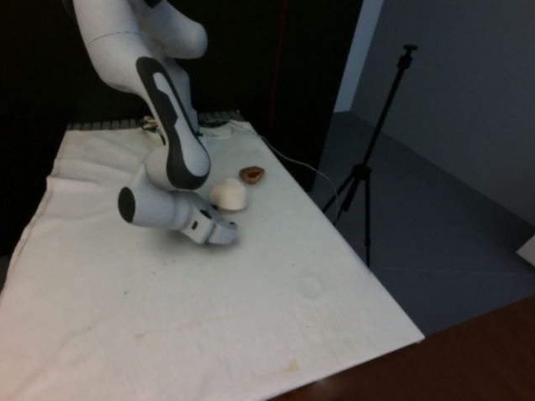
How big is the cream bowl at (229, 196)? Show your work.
Actual span ≈ 11.0 cm
Edge pixels: (210, 193), (247, 193)
Apparent span = 247 - 210 = 37 px
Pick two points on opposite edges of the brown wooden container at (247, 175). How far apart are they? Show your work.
Actual span ≈ 8.2 cm
Edge pixels: (239, 175), (263, 175)
Apparent span = 263 - 239 = 24 px
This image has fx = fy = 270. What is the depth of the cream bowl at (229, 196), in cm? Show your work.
Depth = focal length * actual span / apparent span = 270 * 11.0 / 37 = 80.3 cm
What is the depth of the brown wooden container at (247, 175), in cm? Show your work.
Depth = focal length * actual span / apparent span = 270 * 8.2 / 24 = 92.2 cm
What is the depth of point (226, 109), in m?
1.418
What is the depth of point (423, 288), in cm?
148.8
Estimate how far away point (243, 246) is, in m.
0.704
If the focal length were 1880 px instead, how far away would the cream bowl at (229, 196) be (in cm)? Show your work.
Depth = focal length * actual span / apparent span = 1880 * 11.0 / 37 = 558.9 cm
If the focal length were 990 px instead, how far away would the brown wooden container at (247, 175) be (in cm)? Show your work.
Depth = focal length * actual span / apparent span = 990 * 8.2 / 24 = 338.2 cm
